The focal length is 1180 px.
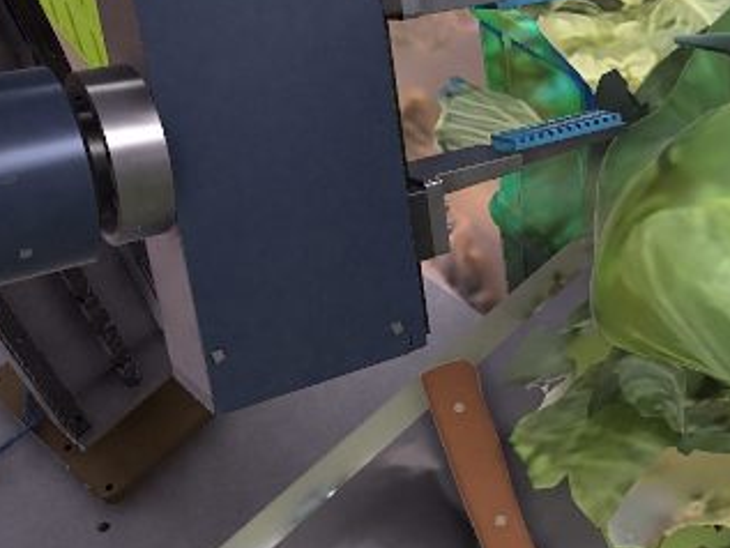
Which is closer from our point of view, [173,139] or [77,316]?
[173,139]

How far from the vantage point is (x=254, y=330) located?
361 mm

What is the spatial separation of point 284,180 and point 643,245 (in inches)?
4.94

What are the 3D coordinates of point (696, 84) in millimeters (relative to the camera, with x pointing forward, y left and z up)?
(464, -133, 77)

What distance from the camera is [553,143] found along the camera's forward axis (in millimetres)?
410

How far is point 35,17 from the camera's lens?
2.571 feet

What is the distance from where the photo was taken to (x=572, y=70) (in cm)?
100.7

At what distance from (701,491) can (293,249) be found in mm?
189

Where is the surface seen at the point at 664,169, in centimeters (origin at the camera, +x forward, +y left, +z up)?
(39.8, -10.3, 3.6)

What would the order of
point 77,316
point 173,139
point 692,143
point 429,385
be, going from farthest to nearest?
point 77,316 > point 429,385 > point 692,143 > point 173,139

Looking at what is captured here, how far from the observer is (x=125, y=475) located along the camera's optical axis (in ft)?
3.46

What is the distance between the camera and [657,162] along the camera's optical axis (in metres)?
0.41

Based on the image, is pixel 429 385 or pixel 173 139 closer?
pixel 173 139

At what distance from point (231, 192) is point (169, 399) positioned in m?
0.77

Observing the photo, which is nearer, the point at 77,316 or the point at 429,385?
the point at 429,385

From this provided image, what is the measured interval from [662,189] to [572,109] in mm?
684

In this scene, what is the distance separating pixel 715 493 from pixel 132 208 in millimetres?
241

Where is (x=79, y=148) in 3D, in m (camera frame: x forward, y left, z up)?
(0.321, 0.075, 0.033)

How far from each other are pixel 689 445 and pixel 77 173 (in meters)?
0.27

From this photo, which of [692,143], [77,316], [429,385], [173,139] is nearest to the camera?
[173,139]

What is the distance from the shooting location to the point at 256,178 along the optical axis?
0.35m

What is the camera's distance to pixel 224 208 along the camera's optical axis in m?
0.35

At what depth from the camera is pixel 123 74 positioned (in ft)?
1.11
